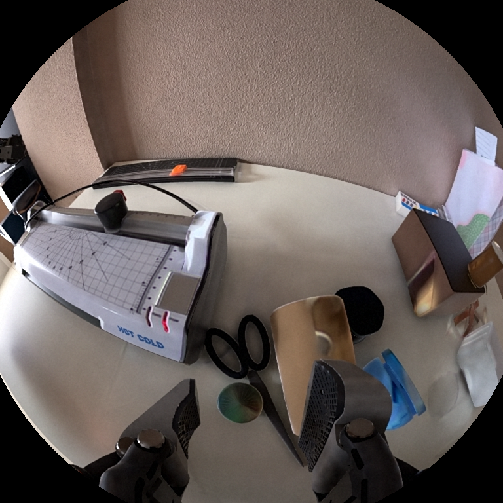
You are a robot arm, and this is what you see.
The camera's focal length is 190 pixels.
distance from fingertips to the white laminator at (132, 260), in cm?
14.8

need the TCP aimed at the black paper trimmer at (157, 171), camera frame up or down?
up

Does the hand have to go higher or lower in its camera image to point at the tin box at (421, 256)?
up

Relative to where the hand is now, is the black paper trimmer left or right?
left

